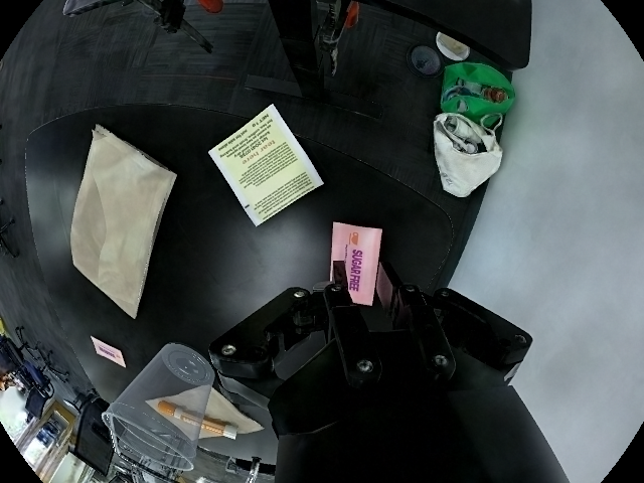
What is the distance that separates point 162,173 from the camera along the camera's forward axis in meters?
0.161

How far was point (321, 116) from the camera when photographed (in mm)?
1036

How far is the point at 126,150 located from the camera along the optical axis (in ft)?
0.509

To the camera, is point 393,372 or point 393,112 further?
point 393,112

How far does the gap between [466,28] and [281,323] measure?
0.269m

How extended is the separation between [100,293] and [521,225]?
1132mm

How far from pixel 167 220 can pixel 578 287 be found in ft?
2.915

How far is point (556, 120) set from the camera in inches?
21.95

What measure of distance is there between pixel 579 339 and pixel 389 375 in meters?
0.761

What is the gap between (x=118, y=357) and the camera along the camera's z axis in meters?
0.240

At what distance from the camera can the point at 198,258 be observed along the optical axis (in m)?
0.191

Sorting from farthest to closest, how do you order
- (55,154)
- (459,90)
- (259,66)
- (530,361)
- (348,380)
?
(259,66) > (459,90) > (530,361) > (55,154) > (348,380)

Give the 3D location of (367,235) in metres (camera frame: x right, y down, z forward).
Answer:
(0.031, -0.004, 0.171)

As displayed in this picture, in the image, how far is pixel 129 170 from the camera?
16.1cm

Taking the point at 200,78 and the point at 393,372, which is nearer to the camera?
the point at 393,372

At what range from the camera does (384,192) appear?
173 mm

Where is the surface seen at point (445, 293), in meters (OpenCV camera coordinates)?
(0.065, 0.027, 0.121)
